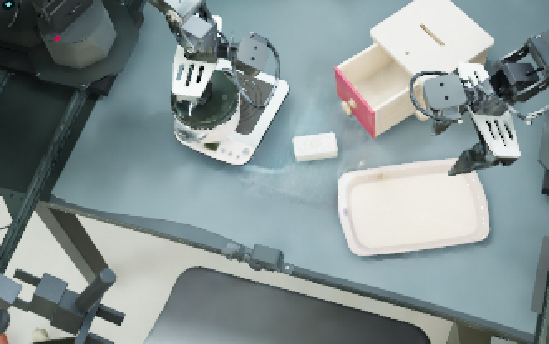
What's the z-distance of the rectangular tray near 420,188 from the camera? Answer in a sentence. From the lens, the rectangular tray near 420,188 is about 1.41 m away.
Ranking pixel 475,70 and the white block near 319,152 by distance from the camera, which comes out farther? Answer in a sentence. Between pixel 475,70 and the white block near 319,152, the greater distance from the camera belongs to the white block near 319,152.
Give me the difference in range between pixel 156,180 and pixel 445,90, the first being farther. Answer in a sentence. Seen from the camera, pixel 156,180 lies further off than pixel 445,90 by about 0.37 m.
